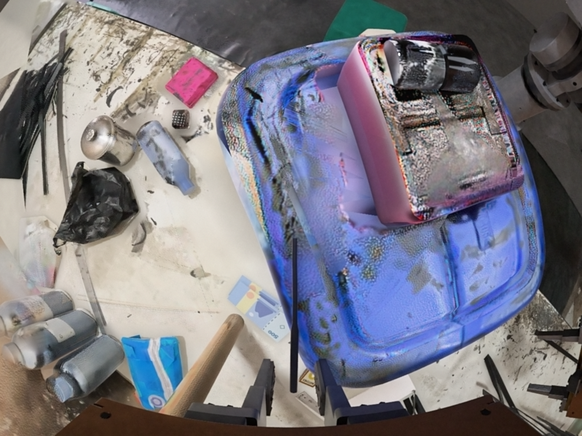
### How far is the thin black rod at (292, 369) from where the picture was taken?
154 millimeters from the camera.

### For the black plastic bag at (91, 190) and the steel ruler at (60, 101), which is farther from the camera?
The steel ruler.

### What distance separates the grey bottle at (58, 334) from the camera?
It's roughly 379 millimeters from the lens.

